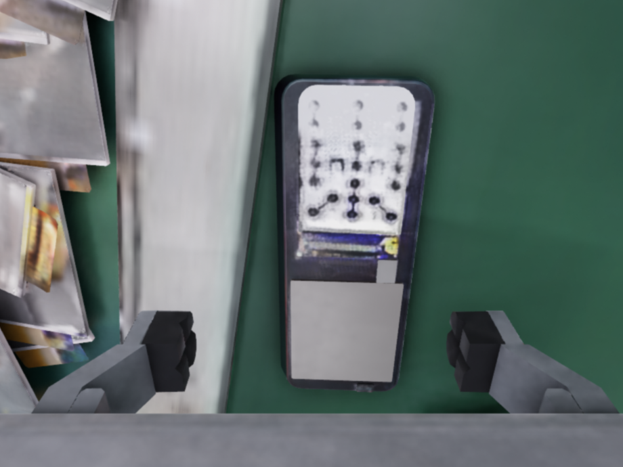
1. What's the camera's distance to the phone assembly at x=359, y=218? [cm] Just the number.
16.4
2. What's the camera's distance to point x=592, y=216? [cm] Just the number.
17.2
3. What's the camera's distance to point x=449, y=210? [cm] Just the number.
17.3
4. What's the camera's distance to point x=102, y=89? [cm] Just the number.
15.2
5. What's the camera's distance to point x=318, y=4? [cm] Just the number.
14.4
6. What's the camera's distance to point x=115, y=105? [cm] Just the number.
15.4
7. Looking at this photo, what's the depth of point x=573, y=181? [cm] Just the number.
16.6
